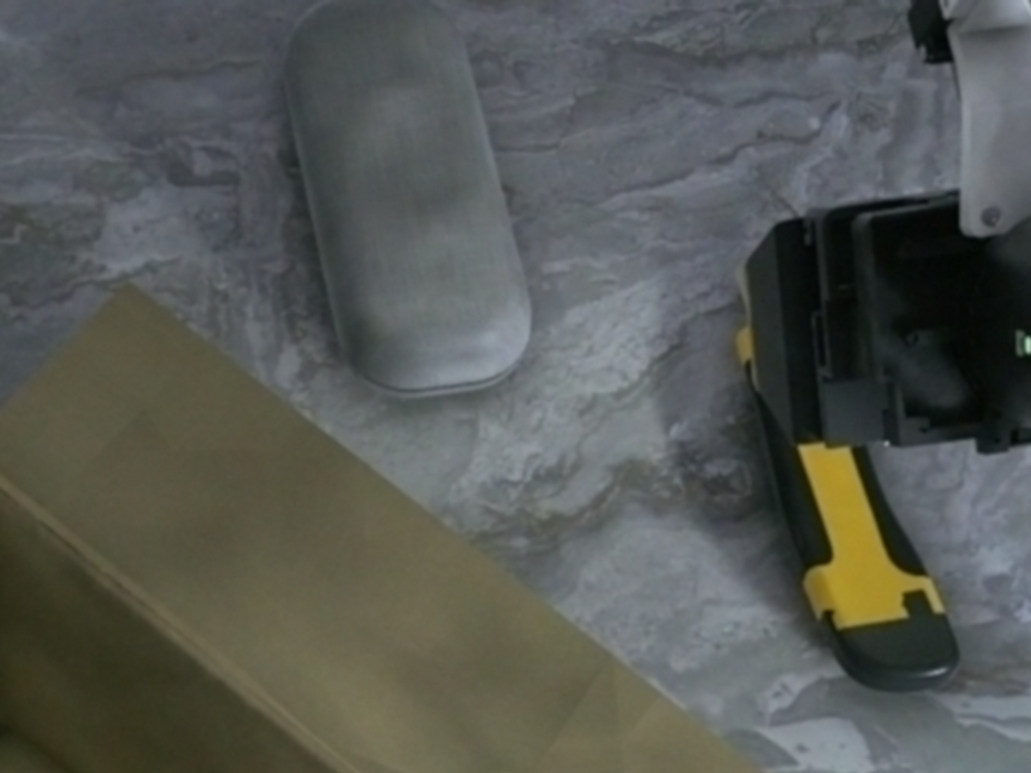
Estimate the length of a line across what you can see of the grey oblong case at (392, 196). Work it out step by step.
Real size ≈ 6.5 cm
Edge pixels: (310, 214), (497, 174)
Apparent size = √((497 - 310)² + (214 - 174)²) = 191 px
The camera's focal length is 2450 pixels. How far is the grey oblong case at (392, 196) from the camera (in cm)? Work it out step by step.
Depth = focal length · real size / apparent size = 2450 · 6.5 / 191 = 83.4 cm
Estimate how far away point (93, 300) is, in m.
0.84
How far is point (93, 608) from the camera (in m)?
0.63
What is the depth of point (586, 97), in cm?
89.4
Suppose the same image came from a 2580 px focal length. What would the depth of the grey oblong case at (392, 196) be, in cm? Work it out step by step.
Depth = focal length · real size / apparent size = 2580 · 6.5 / 191 = 87.8 cm
